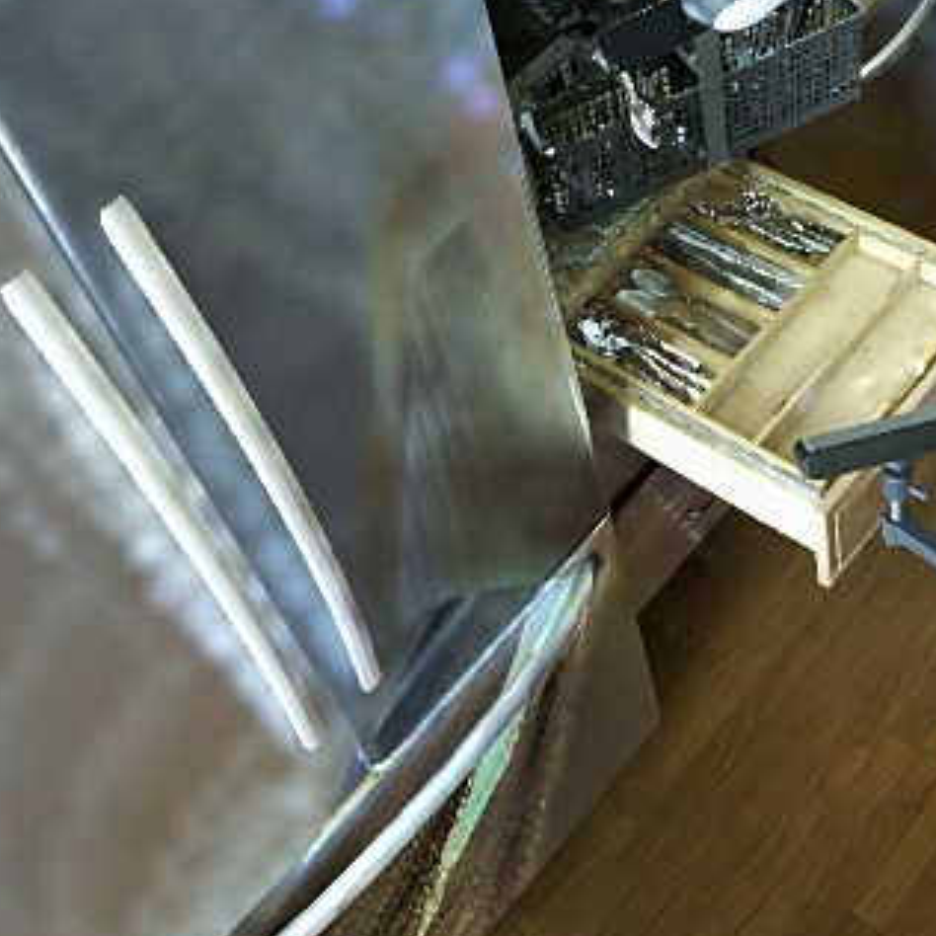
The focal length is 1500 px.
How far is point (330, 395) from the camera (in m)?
1.41
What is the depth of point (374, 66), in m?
1.27
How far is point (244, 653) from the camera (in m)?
1.48
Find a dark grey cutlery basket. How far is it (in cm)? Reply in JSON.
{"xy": [697, 108], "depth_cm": 194.4}
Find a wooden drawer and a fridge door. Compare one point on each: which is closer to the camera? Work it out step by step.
Wooden drawer: at (872, 356), depth ≈ 193.6 cm
Fridge door: at (256, 131), depth ≈ 119.3 cm
Compare the depths: 119.3 < 193.6
Closer to the camera: fridge door
